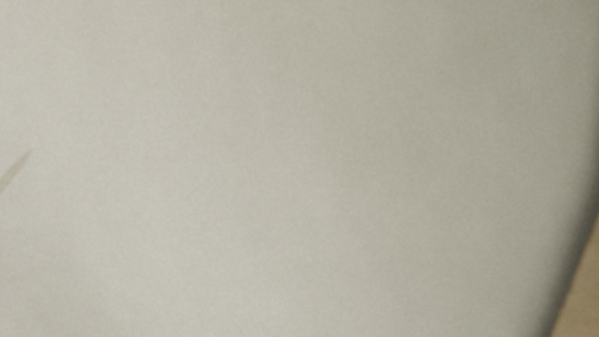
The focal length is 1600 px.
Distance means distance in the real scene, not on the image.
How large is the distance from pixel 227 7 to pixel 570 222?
1.94 inches

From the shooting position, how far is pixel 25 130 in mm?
193

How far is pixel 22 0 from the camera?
19.0 cm

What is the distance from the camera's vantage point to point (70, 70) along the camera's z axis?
7.54 inches

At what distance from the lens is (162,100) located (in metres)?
0.193

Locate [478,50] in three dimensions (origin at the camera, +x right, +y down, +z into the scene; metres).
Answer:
(0.021, -0.014, 0.192)

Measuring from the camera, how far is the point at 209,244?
0.643ft

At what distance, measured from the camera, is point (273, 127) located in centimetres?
19.3

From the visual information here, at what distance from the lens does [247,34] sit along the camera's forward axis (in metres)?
0.191

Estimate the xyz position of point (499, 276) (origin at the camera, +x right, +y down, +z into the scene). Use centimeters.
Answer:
(2.5, 1.3, 19.7)

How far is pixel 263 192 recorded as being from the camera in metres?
0.195

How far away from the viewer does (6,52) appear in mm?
191

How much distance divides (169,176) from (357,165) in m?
0.023

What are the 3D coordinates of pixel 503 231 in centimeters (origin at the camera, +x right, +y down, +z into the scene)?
(2.5, 0.8, 19.6)
